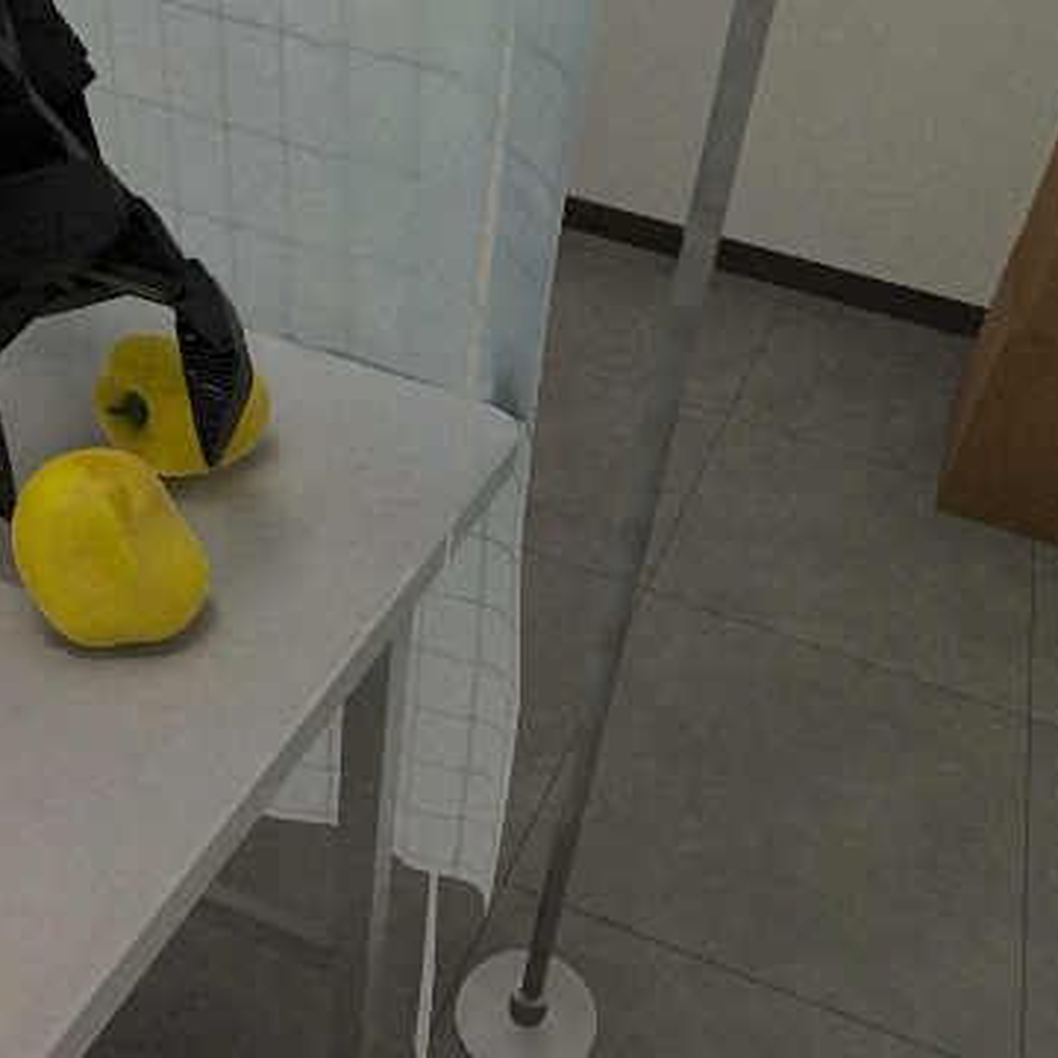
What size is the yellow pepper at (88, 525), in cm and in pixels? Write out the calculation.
Actual span ≈ 9.5 cm
Edge pixels: (50, 461), (158, 640)
Span in pixels = √((158 − 50)² + (640 − 461)²) = 209 px
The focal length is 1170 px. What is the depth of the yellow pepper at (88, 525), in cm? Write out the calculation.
Depth = focal length × actual span ÷ span in pixels = 1170 × 9.5 ÷ 209 = 53.2 cm
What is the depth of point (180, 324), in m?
0.549
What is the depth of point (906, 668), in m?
1.770
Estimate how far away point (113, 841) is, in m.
0.470
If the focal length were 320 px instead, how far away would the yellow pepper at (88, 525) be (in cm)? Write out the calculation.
Depth = focal length × actual span ÷ span in pixels = 320 × 9.5 ÷ 209 = 14.5 cm
